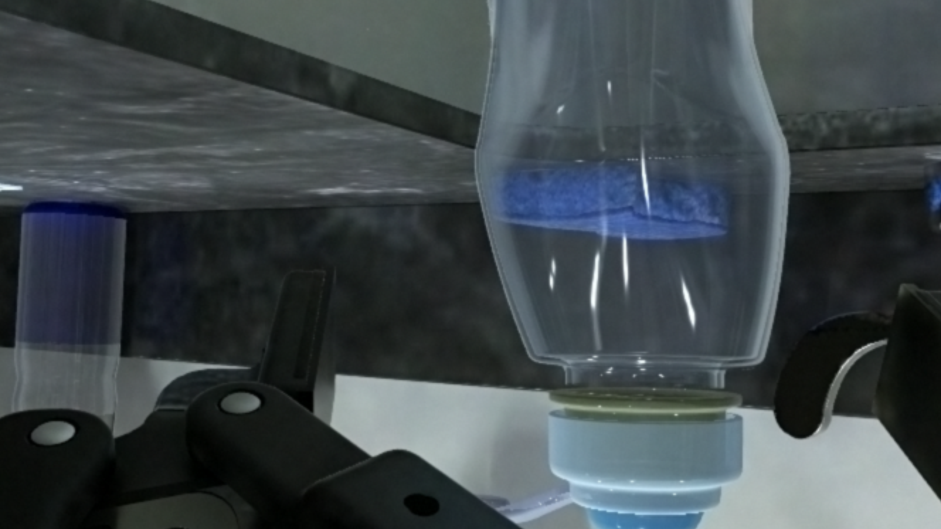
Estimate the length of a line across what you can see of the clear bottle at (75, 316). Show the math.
True size ≈ 6.4 cm
Opposite edges: (17, 313), (121, 319)
Apparent size = √((121 − 17)² + (319 − 313)²) = 104 px
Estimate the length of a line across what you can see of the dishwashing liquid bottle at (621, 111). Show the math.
True size ≈ 4.4 cm
Opposite edges: (482, 113), (773, 109)
Apparent size = √((773 − 482)² + (113 − 109)²) = 291 px
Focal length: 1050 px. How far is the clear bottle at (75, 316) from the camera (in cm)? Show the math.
Depth = focal length × true size / apparent size = 1050 × 6.4 / 104 = 64.6 cm
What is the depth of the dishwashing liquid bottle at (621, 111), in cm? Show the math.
Depth = focal length × true size / apparent size = 1050 × 4.4 / 291 = 15.9 cm
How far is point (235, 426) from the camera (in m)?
0.110
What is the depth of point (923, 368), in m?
0.149
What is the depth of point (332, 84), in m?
0.320
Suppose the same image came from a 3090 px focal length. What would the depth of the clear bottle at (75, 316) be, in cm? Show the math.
Depth = focal length × true size / apparent size = 3090 × 6.4 / 104 = 190.2 cm
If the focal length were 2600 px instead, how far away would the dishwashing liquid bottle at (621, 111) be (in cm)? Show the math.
Depth = focal length × true size / apparent size = 2600 × 4.4 / 291 = 39.3 cm
